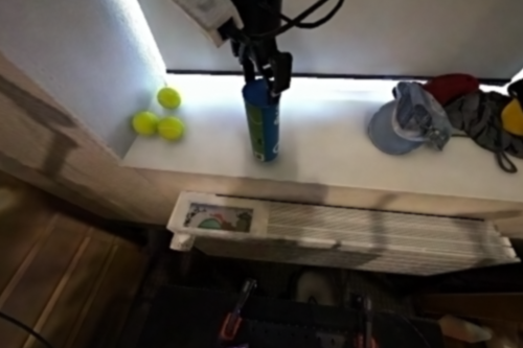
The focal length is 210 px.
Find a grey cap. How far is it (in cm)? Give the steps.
Position in the image: (401, 116)
Edges: (383, 105), (442, 149)
Apparent span = √((442 − 383)² + (149 − 105)²) = 74 px
Real span ≈ 22.1 cm
Depth = focal length × real span / apparent span = 210 × 22.1 / 74 = 62.7 cm
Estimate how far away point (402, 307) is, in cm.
106.5
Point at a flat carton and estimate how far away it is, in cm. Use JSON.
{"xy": [94, 319], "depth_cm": 81.7}
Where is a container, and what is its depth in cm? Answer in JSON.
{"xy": [256, 120], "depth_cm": 43.0}
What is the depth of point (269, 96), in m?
0.366
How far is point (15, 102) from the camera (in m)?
0.404
